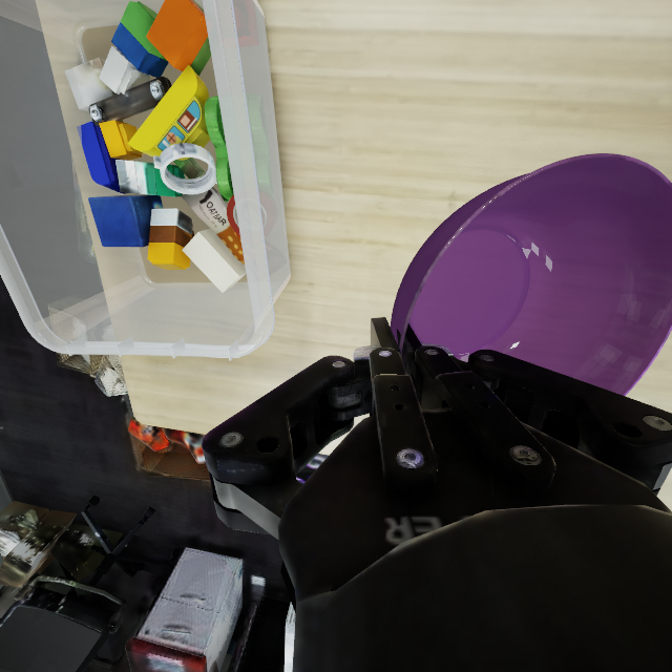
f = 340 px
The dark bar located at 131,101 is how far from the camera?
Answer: 13.2 inches.
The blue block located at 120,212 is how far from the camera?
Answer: 14.2 inches.
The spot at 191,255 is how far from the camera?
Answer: 15.3 inches.
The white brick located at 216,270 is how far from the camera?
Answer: 15.4 inches.
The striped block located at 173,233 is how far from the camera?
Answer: 14.8 inches.
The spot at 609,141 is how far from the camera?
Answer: 12.4 inches.
